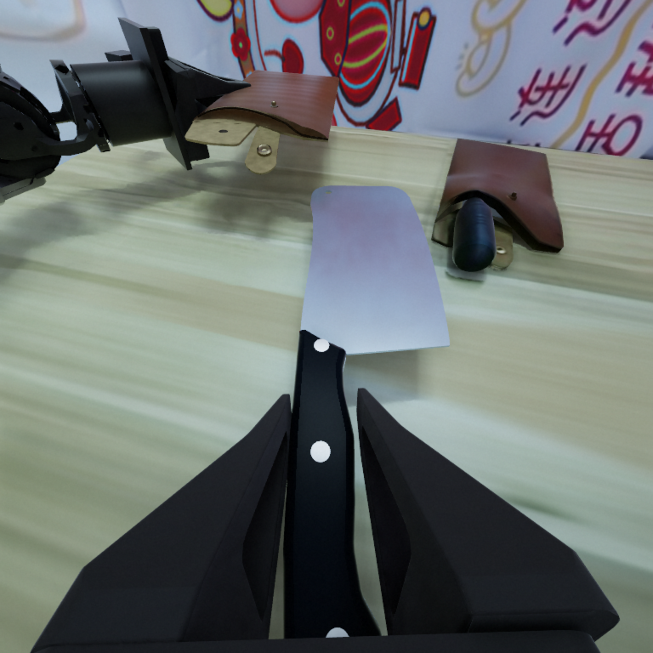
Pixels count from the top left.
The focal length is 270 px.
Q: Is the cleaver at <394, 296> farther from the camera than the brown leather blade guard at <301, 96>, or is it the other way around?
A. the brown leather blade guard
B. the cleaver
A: A.
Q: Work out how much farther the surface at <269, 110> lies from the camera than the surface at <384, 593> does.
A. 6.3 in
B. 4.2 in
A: A.
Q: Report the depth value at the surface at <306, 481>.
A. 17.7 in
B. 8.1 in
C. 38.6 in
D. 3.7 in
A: D.
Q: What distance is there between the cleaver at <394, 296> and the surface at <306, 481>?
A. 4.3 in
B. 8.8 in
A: A.
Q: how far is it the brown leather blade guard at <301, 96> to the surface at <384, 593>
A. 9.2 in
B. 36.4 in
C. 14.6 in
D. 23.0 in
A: C.
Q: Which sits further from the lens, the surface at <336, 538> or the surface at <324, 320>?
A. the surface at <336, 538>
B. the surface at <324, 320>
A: B.
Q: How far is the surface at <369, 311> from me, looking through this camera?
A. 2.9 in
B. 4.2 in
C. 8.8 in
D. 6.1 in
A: D.
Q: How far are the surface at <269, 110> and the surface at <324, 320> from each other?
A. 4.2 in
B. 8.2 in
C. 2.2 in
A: B.
